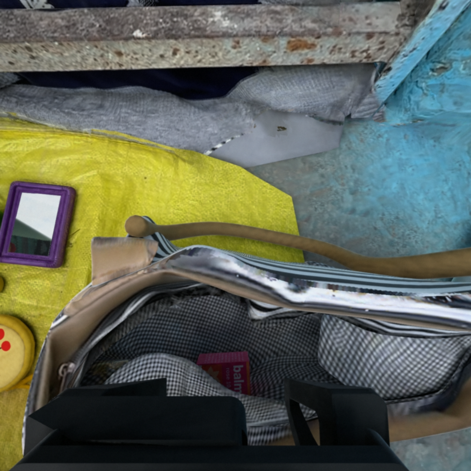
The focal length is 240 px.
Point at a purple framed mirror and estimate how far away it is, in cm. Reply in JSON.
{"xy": [38, 239], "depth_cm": 33.7}
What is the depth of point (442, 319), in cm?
10.0
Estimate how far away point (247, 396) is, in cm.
17.8
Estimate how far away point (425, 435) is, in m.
0.17
